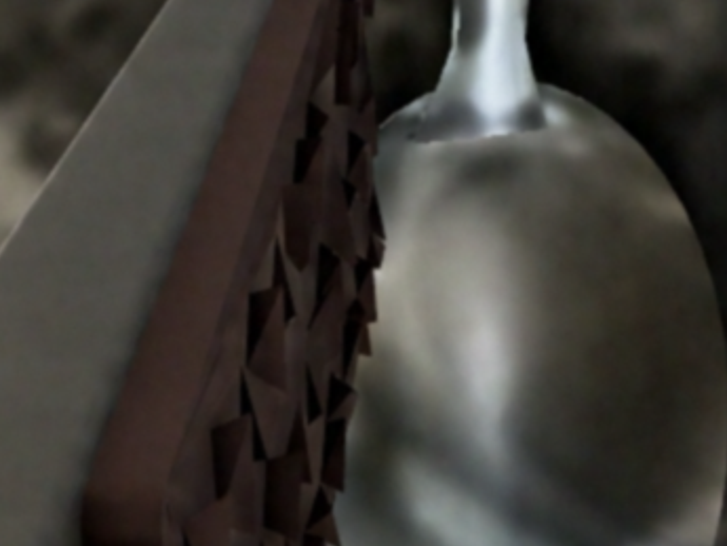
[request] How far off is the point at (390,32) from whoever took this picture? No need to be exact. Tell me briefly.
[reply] Roughly 12 centimeters.
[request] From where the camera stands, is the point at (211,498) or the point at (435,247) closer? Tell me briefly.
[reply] The closer one is the point at (211,498).
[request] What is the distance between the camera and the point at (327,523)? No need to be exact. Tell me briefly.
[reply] The camera is 7 centimeters from the point at (327,523).
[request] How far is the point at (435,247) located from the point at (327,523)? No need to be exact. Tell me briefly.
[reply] Estimated: 5 centimeters.
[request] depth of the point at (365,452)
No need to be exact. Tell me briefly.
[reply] It's 12 centimeters away.
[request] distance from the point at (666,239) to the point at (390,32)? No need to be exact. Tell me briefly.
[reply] ~2 centimeters
